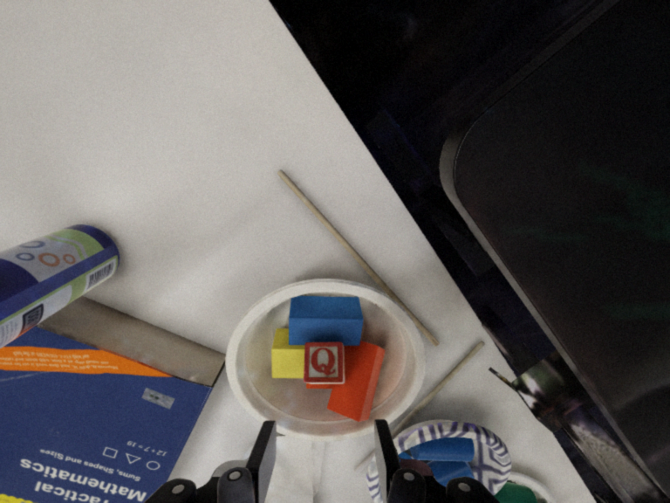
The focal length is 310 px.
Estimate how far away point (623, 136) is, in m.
0.103
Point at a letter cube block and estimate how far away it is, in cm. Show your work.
Location: (317, 354)
Edge pixels: (304, 362), (344, 362)
Size in pixels = 344 − 304 = 40 px
Physical size ≈ 3.1 cm
Distance = focal length × physical size / size in pixels = 310 × 3.1 / 40 = 24.0 cm
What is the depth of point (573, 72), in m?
0.097
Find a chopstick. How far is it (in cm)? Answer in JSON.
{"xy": [447, 379], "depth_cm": 31.5}
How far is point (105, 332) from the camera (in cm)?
26.0
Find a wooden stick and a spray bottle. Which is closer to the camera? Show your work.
Wooden stick: at (419, 324), depth ≈ 29.0 cm
Spray bottle: at (41, 275), depth ≈ 19.2 cm
Compare the depths: 19.2 < 29.0
Closer to the camera: spray bottle
